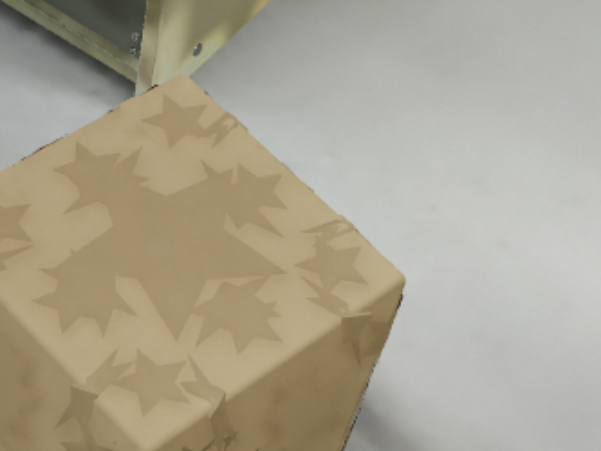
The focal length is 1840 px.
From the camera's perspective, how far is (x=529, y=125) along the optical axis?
1.278 meters

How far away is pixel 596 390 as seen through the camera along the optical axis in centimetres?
114.2

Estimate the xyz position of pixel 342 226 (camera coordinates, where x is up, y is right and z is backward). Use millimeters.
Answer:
(0, 22, -958)

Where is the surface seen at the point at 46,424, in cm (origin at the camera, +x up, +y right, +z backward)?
(-9.6, -12.3, -88.6)

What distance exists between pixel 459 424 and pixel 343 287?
0.693 ft

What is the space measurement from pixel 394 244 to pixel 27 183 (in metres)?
0.321

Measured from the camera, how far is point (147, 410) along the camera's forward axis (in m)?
0.866

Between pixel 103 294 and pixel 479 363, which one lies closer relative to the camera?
pixel 103 294

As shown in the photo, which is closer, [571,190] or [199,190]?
[199,190]

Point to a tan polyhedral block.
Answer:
[62,303]

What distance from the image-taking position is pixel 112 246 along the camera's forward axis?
92.4 cm

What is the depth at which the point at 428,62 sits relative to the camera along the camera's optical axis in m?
1.301

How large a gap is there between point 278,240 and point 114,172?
93mm

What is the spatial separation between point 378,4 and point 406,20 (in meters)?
0.025

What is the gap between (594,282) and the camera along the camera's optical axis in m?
1.197

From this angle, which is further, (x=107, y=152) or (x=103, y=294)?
(x=107, y=152)

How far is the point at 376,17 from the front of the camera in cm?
132.2

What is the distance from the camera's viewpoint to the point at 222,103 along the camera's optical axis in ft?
4.083
